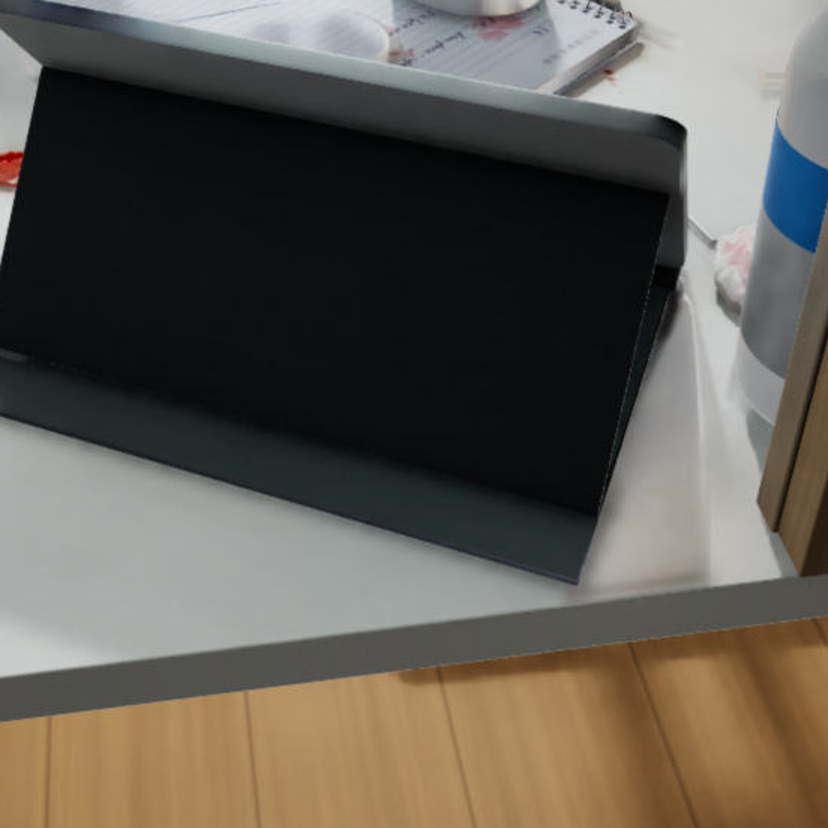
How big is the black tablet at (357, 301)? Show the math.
Physical span ≈ 25.9 cm
Edges: (6, 236), (649, 355)
Apparent span = sqrt((649 - 6)^2 + (355 - 236)^2) = 654 px
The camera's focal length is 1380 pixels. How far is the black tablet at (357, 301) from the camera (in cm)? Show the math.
Depth = focal length * physical span / apparent span = 1380 * 25.9 / 654 = 54.7 cm
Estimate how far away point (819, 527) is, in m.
0.46
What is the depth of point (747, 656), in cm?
134.4
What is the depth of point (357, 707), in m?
1.32
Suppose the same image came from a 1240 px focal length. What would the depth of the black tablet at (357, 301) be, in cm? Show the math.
Depth = focal length * physical span / apparent span = 1240 * 25.9 / 654 = 49.1 cm
